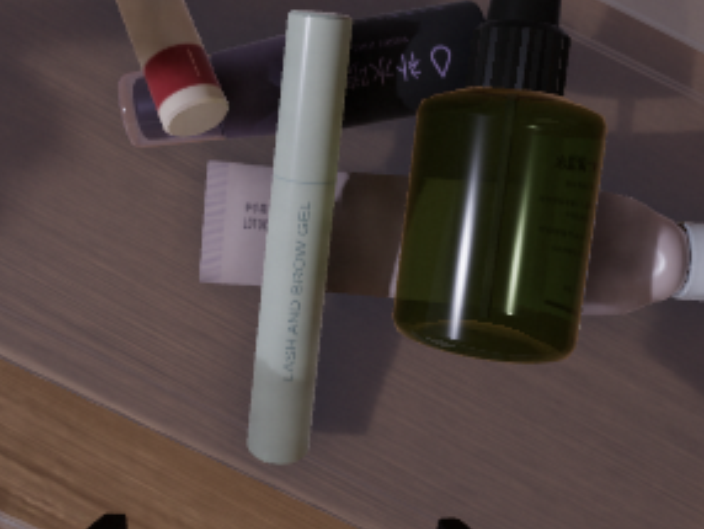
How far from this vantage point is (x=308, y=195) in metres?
0.18

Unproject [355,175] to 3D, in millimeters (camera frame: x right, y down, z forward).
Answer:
(1, -24, 211)

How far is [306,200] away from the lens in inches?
7.16

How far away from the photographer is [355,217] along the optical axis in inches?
8.29

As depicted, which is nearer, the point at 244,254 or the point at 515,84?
the point at 515,84

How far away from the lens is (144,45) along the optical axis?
176 mm

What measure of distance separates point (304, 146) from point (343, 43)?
0.080 ft

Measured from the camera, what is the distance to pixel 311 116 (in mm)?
175

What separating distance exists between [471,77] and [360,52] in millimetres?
28

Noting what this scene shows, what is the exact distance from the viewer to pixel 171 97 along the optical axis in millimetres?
171

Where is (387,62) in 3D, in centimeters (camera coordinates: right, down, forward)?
(0.8, -4.8, 18.8)

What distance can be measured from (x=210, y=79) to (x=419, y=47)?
5.1cm

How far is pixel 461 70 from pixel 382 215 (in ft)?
0.14

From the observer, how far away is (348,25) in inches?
6.79

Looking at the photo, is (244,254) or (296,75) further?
(244,254)

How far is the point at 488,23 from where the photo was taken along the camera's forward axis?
175 millimetres

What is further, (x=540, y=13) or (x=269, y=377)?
(x=269, y=377)

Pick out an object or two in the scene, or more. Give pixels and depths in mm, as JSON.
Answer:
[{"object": "green spray bottle", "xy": [530, 168], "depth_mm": 164}, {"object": "pale green tube", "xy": [311, 116], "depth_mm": 175}]
